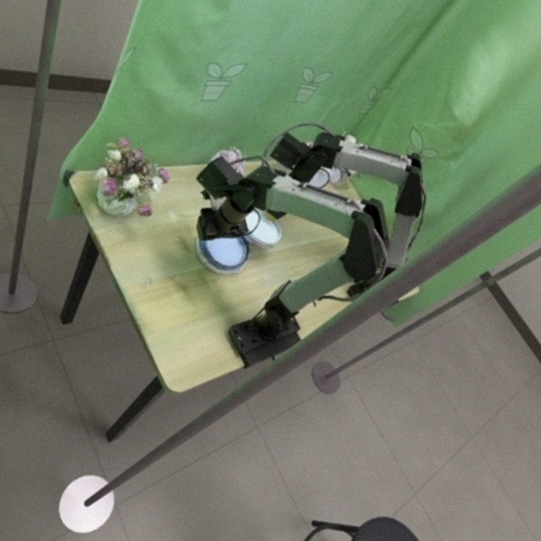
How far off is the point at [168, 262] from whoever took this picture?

about 1.07 m

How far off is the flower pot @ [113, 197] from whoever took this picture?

about 1.02 m

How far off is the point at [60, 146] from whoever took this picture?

about 2.03 m

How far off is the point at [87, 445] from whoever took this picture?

about 1.44 m

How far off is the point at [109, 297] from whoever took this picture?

about 1.76 m

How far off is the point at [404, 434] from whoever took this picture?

about 2.16 m

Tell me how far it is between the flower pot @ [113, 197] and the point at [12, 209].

about 0.99 m

